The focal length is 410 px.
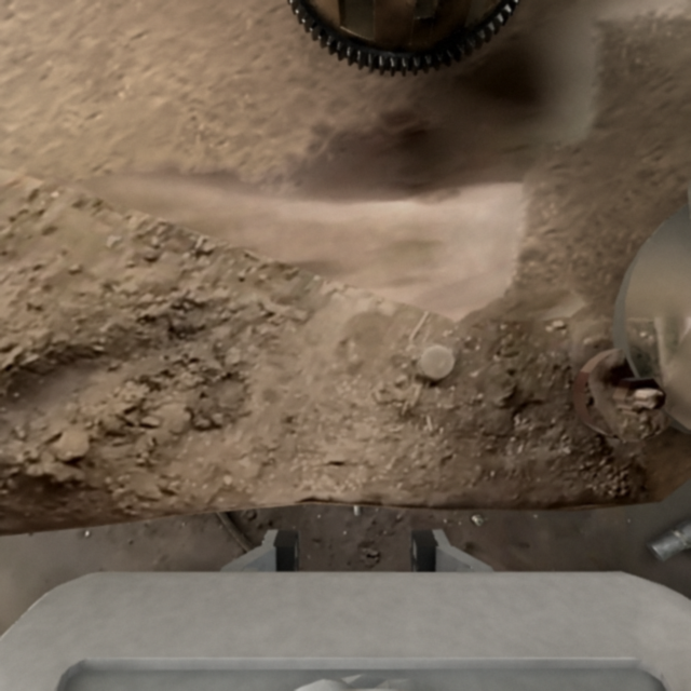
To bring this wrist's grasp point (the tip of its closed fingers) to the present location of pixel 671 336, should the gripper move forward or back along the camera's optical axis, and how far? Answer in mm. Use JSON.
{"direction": "forward", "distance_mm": 30}

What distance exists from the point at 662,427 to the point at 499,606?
169 mm

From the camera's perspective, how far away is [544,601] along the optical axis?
12.3cm

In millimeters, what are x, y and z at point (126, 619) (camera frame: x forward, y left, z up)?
(116, 62, -78)

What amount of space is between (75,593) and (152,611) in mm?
30

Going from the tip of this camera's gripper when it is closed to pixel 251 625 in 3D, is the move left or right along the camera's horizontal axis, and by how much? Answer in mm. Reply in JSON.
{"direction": "left", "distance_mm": 31}

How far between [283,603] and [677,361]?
0.23 meters

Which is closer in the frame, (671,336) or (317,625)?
(317,625)

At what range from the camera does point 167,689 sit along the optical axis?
0.10 metres

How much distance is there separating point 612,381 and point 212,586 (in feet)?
0.72

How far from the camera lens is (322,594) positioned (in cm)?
12.6

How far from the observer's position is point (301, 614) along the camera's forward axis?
0.12 metres

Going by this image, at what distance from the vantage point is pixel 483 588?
0.13 meters

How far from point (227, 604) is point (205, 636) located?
0.50 inches

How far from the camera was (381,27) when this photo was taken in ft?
0.55

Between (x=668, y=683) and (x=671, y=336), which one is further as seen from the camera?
(x=671, y=336)

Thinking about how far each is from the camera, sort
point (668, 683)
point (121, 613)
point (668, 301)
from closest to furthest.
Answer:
point (668, 683)
point (121, 613)
point (668, 301)

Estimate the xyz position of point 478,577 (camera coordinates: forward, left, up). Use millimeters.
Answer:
(135, -44, -76)

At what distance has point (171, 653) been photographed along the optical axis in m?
0.10

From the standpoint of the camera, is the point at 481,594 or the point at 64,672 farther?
the point at 481,594

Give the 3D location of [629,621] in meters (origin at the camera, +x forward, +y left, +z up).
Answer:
(0.115, -0.080, -0.077)

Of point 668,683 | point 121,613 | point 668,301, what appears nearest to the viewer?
point 668,683

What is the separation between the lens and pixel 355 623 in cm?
11.4

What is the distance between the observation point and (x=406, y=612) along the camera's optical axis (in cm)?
11.8

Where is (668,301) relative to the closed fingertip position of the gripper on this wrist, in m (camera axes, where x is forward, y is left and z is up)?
(0.030, -0.170, 0.115)

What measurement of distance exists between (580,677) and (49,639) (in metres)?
0.14

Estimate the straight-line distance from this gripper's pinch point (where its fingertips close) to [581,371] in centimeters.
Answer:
15.9
